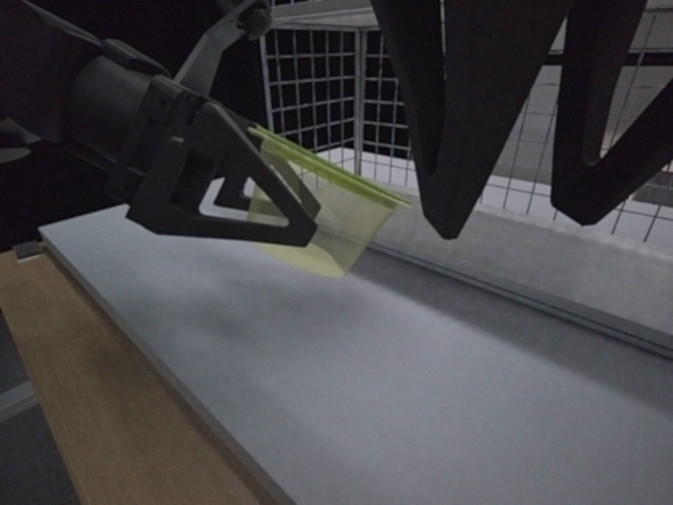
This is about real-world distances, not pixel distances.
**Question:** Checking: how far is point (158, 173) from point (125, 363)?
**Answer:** 0.153 meters

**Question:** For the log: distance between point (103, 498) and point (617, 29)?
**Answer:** 0.262 meters

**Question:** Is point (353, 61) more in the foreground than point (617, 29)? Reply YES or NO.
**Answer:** NO

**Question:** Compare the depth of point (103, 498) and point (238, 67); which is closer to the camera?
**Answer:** point (103, 498)

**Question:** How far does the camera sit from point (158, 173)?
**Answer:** 0.167 meters

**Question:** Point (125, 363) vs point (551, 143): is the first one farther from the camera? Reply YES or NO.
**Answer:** NO

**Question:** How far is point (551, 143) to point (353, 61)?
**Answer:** 1.197 meters

